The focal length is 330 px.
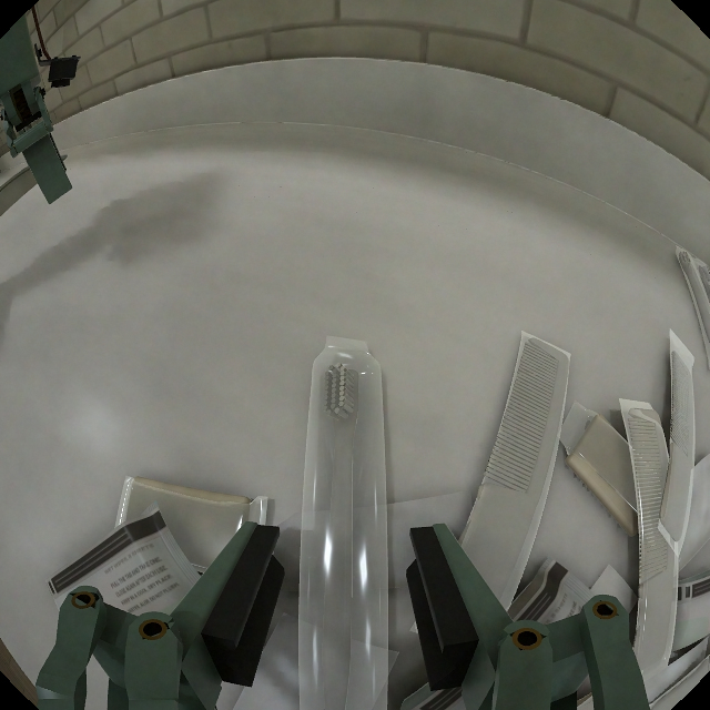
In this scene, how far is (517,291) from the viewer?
0.623 feet

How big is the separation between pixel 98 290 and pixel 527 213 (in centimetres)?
36.5

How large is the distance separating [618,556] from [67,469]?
289 millimetres

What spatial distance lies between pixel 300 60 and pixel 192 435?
0.44 metres

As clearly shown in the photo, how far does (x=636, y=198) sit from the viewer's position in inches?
9.87

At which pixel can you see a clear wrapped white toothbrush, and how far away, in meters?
(336, 556), 0.097 meters

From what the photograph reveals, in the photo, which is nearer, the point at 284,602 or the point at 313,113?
the point at 284,602

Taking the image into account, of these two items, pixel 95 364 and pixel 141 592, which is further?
pixel 95 364

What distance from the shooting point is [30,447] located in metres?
0.13

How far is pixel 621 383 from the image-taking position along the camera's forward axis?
15.2 centimetres

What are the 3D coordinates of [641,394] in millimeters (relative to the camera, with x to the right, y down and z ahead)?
(178, 24, 147)

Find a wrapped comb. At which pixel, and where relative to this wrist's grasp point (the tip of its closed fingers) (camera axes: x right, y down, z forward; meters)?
(682, 416), offset (0.197, -0.030, 0.025)

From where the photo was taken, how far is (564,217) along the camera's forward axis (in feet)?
0.81

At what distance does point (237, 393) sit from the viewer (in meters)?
0.15

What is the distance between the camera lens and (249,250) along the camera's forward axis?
0.21 metres

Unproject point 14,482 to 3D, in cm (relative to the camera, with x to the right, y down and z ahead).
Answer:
(-21.2, 7.9, 11.3)

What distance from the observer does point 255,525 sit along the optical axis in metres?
0.09

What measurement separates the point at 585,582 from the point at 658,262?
0.32 metres

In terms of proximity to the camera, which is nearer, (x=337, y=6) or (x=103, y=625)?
(x=103, y=625)
